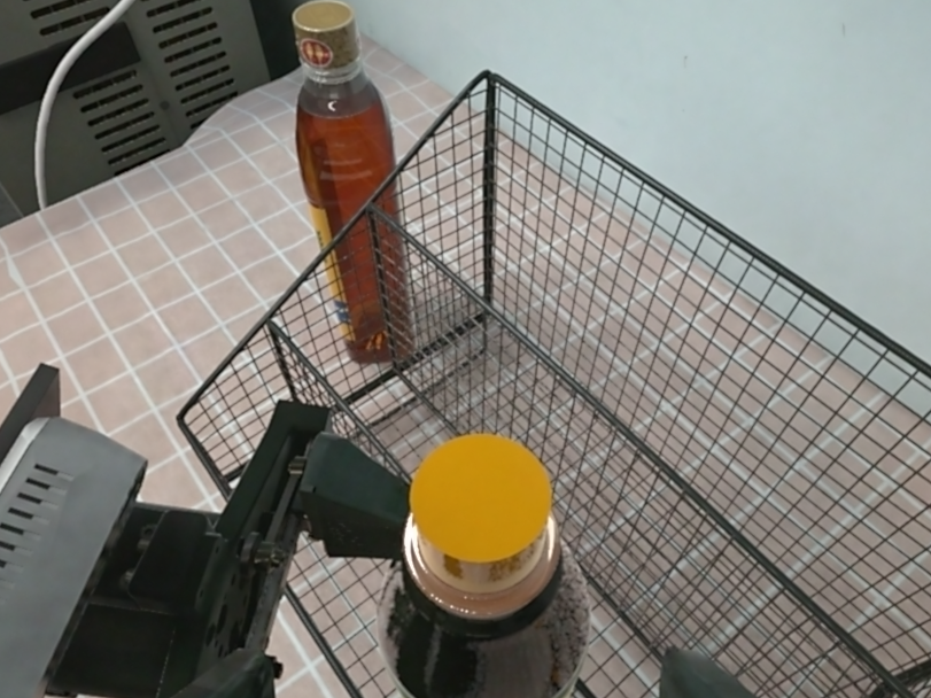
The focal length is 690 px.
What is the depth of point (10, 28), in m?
0.666
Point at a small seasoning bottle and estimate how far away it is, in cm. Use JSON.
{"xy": [518, 645], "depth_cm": 14.3}
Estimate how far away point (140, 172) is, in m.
0.695
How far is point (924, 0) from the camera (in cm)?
38.1
